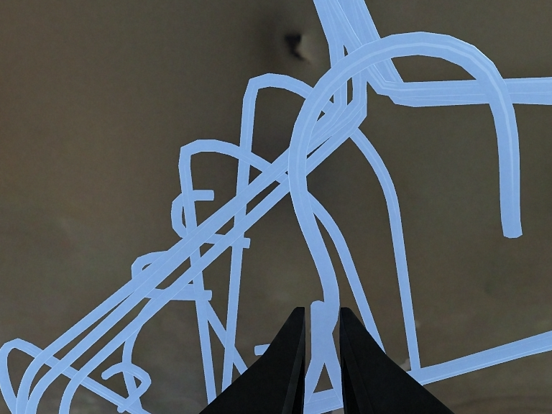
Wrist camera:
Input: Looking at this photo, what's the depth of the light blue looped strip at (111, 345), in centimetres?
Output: 16.5
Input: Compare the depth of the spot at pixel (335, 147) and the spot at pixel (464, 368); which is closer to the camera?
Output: spot at pixel (335, 147)
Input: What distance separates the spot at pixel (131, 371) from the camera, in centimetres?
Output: 18.8
